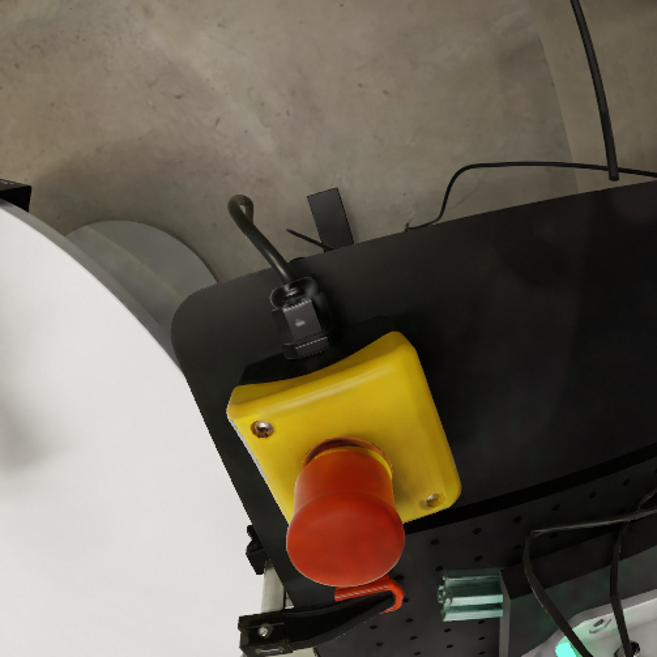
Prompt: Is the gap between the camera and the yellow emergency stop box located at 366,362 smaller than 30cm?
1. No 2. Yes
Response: 2. Yes

